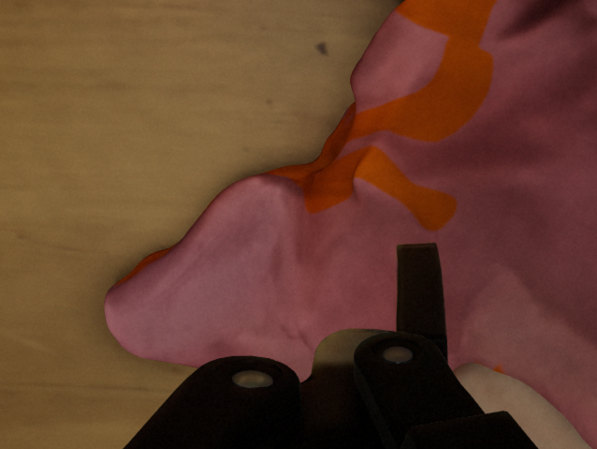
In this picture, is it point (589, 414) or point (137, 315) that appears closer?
point (589, 414)

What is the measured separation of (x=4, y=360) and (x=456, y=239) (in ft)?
0.675

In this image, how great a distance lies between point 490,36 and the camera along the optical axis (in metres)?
0.258

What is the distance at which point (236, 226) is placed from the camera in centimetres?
33.9

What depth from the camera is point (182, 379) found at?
38.2 cm

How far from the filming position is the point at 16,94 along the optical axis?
0.349 meters

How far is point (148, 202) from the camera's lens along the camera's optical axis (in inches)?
14.09

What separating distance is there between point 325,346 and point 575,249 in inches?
6.06

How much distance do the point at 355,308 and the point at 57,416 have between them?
151mm

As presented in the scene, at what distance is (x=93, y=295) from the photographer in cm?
37.4

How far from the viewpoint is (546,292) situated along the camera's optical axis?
0.282 m

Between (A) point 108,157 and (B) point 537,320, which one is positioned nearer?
(B) point 537,320

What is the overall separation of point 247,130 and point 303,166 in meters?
0.025

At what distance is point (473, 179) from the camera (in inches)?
10.35

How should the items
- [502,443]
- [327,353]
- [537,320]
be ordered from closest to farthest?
1. [502,443]
2. [327,353]
3. [537,320]

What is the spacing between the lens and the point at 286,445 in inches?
4.51

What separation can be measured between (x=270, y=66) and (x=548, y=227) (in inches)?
4.86

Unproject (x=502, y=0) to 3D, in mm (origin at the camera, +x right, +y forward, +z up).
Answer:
(58, 257, 63)

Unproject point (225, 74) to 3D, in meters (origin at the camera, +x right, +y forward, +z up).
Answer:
(-0.027, 0.338, 0.055)

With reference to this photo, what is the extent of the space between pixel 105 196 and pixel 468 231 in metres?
0.151

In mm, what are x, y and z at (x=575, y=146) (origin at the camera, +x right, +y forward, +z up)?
(77, 252, 21)

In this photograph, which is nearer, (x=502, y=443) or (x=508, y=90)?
(x=502, y=443)

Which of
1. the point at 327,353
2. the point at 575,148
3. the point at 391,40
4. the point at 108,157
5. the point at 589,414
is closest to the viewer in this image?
the point at 327,353
